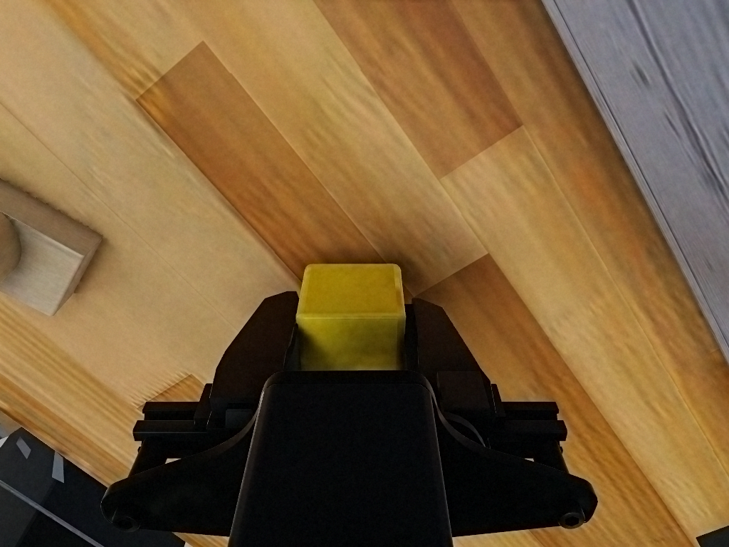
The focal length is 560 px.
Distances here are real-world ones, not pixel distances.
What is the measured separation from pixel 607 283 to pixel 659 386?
5.6cm

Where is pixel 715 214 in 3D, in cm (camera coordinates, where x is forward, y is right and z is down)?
(11.6, 7.2, -1.2)

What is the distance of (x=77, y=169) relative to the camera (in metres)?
0.18

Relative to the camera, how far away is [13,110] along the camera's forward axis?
0.17 m

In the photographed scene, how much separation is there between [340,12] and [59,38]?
0.261 ft

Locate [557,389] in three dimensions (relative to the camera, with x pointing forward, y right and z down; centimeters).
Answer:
(22.2, 7.6, 4.6)

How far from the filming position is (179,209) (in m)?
0.18

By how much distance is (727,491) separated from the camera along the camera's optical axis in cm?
25.1

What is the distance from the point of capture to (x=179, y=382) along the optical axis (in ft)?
0.73

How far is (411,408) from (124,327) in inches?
5.95

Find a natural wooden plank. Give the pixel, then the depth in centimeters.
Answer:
(50, 244), 17.5 centimeters

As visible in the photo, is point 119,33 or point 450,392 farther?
point 119,33

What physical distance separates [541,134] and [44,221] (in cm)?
15.7

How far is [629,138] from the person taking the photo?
150 mm

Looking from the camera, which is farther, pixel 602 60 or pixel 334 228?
pixel 334 228

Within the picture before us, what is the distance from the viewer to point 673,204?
0.483 ft

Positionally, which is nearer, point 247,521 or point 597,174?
point 247,521

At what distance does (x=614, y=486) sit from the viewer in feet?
0.82
